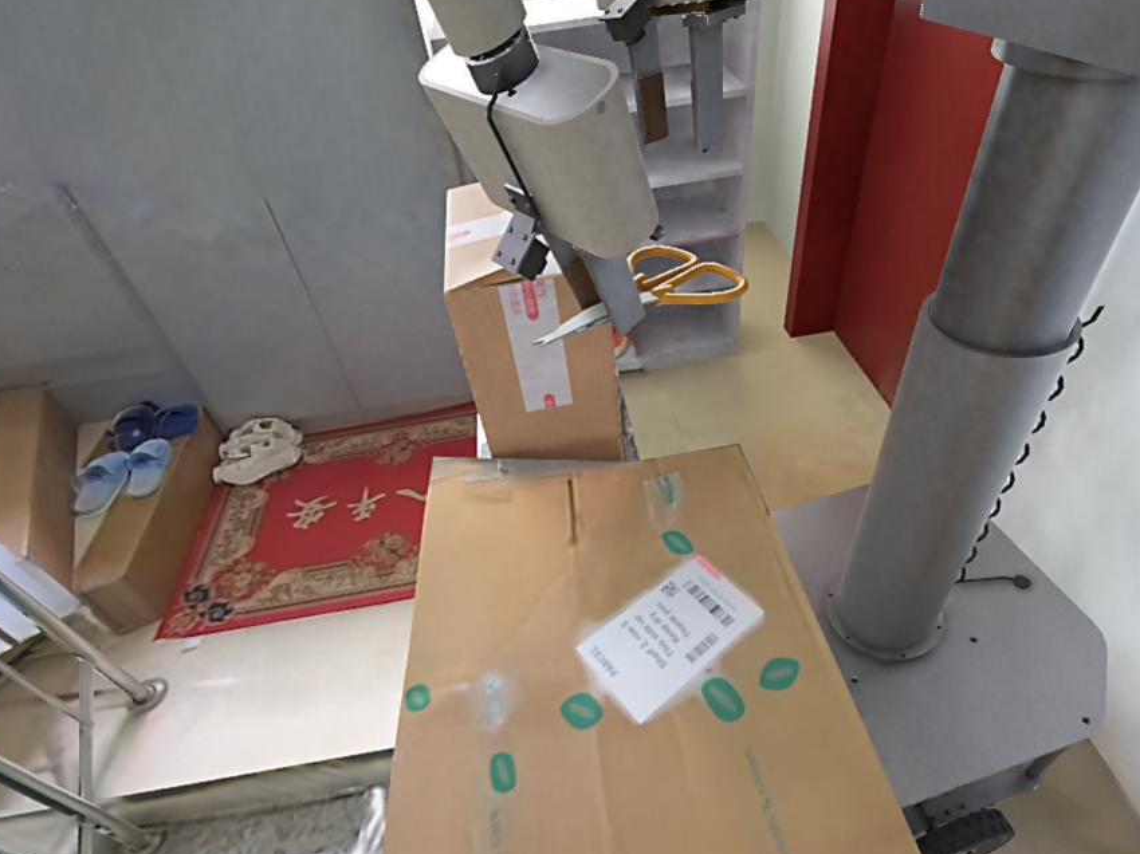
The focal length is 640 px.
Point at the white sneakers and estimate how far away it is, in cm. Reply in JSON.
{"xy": [268, 443], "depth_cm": 207.2}
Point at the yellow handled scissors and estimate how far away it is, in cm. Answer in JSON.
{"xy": [667, 290], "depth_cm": 48.9}
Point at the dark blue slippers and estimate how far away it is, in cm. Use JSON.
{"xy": [184, 433], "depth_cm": 199.4}
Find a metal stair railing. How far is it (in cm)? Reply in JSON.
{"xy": [109, 671], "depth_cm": 148.0}
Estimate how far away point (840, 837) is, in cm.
40.4
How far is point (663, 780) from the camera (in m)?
0.438
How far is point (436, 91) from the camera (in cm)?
36.5
